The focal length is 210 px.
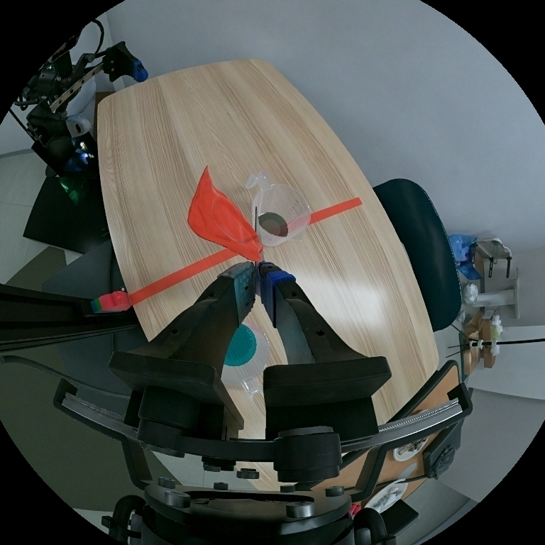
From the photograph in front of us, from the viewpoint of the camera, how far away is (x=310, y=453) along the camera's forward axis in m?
0.028

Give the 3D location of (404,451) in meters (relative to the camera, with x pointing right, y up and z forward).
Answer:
(0.368, -0.499, 0.361)

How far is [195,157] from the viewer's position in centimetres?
39.0

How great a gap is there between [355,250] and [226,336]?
407 mm

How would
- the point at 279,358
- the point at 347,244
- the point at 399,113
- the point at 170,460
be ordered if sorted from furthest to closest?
1. the point at 170,460
2. the point at 399,113
3. the point at 347,244
4. the point at 279,358

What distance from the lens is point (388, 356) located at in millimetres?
419

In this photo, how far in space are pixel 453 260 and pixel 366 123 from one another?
73.5cm

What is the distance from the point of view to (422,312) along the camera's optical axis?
1.513 ft

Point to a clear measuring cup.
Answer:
[279, 203]

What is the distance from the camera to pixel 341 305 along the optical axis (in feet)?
1.343

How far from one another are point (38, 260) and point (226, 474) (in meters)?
1.881

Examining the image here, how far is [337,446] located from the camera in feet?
0.098

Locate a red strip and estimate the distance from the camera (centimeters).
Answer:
(223, 216), 6.3 centimeters

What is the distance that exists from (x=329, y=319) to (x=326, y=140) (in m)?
0.444

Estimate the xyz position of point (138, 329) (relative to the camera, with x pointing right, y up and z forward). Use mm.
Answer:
(-370, -158, 497)

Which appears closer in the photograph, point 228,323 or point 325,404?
point 325,404

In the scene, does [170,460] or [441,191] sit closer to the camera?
[170,460]

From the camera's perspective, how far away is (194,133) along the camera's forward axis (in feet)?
1.308

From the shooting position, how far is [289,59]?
20.36 inches
